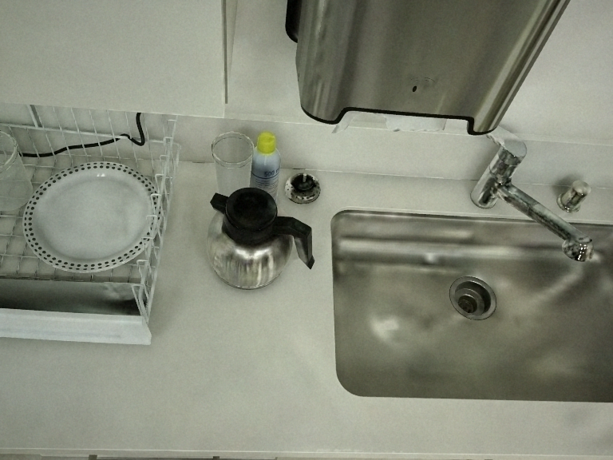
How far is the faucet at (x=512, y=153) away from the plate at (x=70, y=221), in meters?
Around 0.896 meters.
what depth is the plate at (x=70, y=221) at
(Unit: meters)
The depth is 1.088 meters.
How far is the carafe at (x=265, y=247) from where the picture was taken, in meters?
It's 1.010 meters away.
